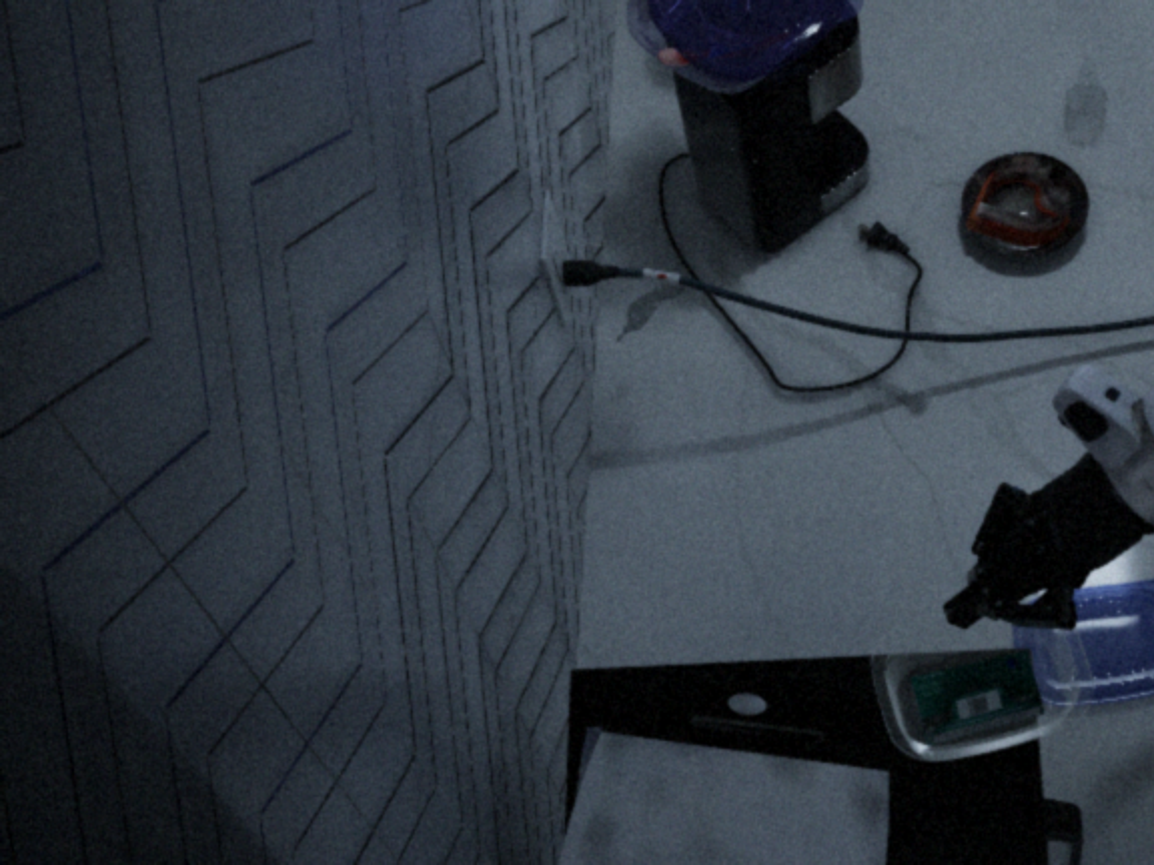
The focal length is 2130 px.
the green pack at column 936, row 695 span (meters): 0.09
measured depth of the green pack at column 936, row 695 (meters): 1.63
the dark cable at column 968, row 337 to the green pack at column 936, row 695 dist (meters): 0.59
